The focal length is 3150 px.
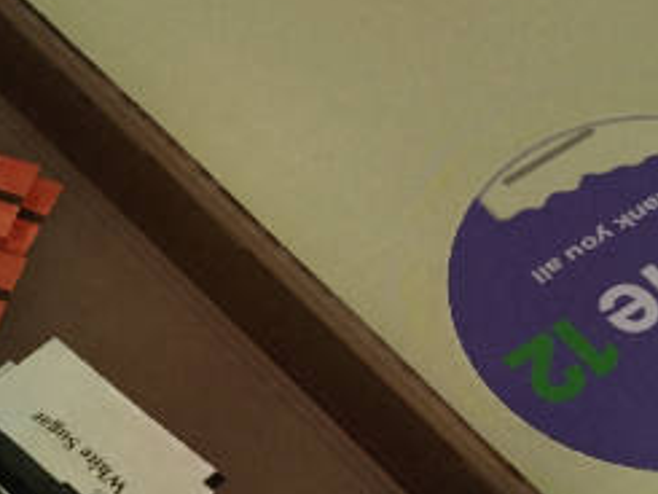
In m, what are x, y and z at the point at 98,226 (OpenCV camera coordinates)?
(-0.060, -0.005, 0.817)

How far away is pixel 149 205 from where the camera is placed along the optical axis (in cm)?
81.1

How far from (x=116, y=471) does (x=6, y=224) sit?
0.327 ft

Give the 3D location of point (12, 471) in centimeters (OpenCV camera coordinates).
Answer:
(-4.8, 3.4, 47.9)

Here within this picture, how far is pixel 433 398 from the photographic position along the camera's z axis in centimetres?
77.2

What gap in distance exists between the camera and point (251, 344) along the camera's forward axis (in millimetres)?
795

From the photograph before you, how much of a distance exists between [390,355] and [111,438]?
81mm

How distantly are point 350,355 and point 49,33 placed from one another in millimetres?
126

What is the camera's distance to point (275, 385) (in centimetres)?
79.1

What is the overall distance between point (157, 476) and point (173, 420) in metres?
0.053

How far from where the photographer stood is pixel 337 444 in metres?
0.782

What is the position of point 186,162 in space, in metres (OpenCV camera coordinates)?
(-0.037, -0.022, 0.810)

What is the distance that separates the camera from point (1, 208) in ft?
2.645

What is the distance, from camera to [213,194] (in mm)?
804

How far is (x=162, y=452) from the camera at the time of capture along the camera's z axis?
0.736 meters

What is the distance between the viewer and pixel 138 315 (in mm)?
801
